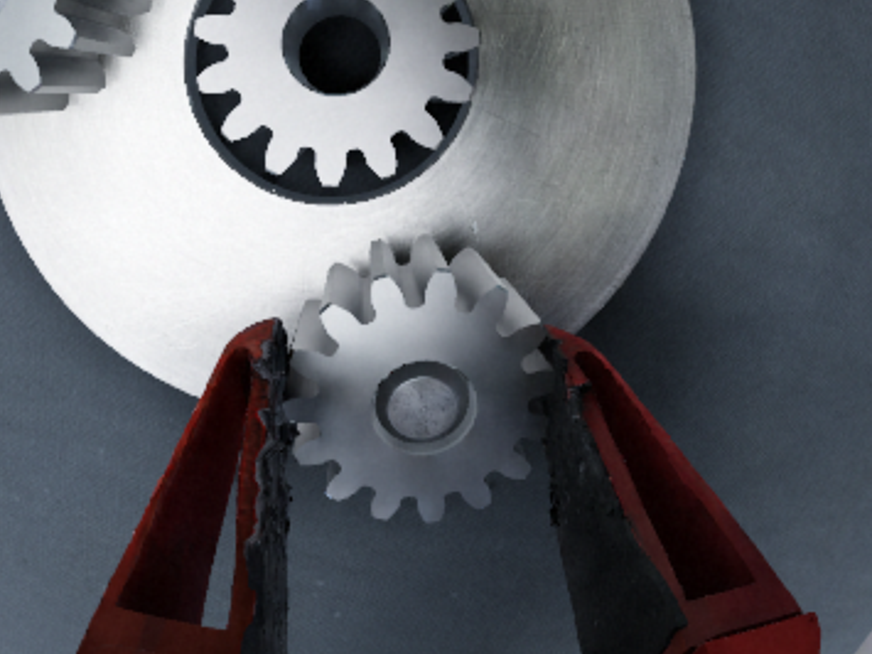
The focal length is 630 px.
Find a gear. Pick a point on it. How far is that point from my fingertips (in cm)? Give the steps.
Where the fingertips would meet: pixel (414, 357), depth ≈ 10.4 cm
Gear: pixel (472, 318), depth ≈ 8.7 cm
Ahead = object depth − fingertip depth = 8.7 − 10.4 = -1.7 cm
Right of the fingertips ≈ 0.7 cm
Down from the fingertips ≈ -0.8 cm
Total distance = √(ahead² + right² + down²) = √((-1.7)² + 0.7² + (-0.8)²) = 2.0 cm
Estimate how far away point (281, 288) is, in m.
0.114
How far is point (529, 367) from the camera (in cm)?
9.1
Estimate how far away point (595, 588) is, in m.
0.065
